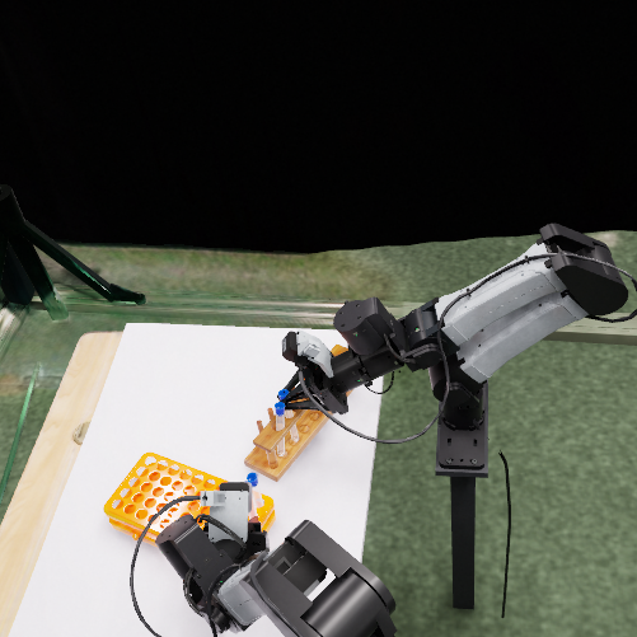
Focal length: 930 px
Work out how far point x=579, y=134 is from the camera's viewpoint. Report lengths in metres. Reply in plain English.
=> From the viewpoint of this photo, point x=579, y=134 is 2.45 meters away.
What's the z-distance of point x=393, y=431 from the camera? Report lengths in metres. Reply in plain English.
=> The camera's distance to point x=393, y=431 comes out to 2.25 meters.
Can you estimate how far point x=402, y=115 is from point x=610, y=445? Report lengths in metres. Reply in plain English.
=> As the crow flies, point x=610, y=445 to point x=402, y=115 is 0.98 meters.
Taking depth into account, what's the distance between point x=490, y=452 and point x=575, y=336? Report lengths in metres. Reply in plain English.
=> Between point x=490, y=452 and point x=575, y=336, the distance is 0.42 meters.
